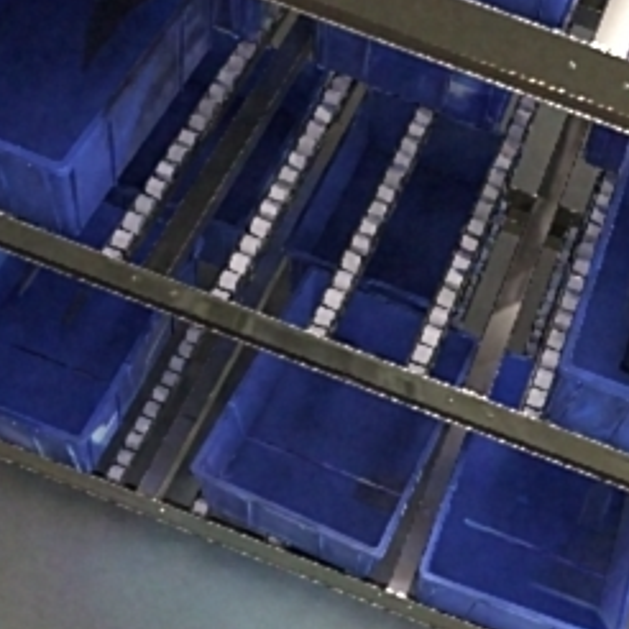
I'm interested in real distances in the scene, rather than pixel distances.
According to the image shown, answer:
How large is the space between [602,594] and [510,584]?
0.177 m

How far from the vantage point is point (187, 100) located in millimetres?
2547

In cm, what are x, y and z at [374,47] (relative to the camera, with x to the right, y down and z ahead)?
(10.0, -43.4, 178.4)

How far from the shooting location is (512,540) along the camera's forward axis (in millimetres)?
2008

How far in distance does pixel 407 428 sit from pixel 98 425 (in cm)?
59.3

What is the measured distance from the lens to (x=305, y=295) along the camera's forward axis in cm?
212.1

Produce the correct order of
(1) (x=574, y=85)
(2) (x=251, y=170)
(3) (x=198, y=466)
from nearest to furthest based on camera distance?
1. (1) (x=574, y=85)
2. (3) (x=198, y=466)
3. (2) (x=251, y=170)

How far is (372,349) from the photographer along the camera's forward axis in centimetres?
221.8

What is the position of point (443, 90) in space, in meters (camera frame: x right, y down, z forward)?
(0.215, -0.369, 1.795)

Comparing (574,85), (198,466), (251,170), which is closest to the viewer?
(574,85)

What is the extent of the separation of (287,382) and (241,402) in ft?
0.665

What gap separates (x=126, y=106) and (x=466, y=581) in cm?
102.8

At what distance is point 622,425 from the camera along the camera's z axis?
4.706ft

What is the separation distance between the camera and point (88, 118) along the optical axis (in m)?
1.762

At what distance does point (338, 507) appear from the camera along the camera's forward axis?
2.027 m

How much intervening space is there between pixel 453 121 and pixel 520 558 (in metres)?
0.959

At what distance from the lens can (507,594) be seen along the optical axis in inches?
76.76

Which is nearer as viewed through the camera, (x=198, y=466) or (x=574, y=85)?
(x=574, y=85)

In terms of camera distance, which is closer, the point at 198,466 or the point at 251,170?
the point at 198,466

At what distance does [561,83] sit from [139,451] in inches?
48.37

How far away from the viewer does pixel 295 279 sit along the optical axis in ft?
7.306

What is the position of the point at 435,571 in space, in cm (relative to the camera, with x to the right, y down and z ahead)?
(22.6, 48.0, 196.7)
